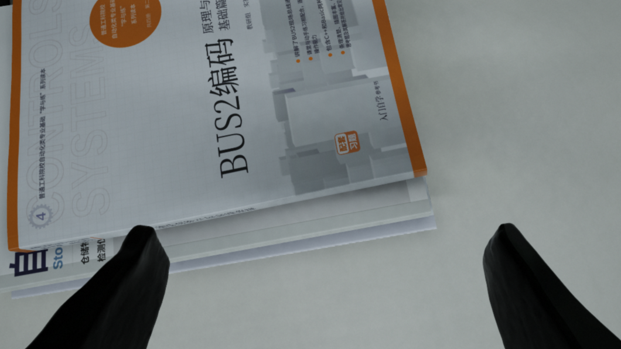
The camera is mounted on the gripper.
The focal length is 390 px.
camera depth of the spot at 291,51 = 0.258 meters.
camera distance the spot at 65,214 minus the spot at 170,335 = -0.056 meters.
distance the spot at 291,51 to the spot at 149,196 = 0.129 meters.
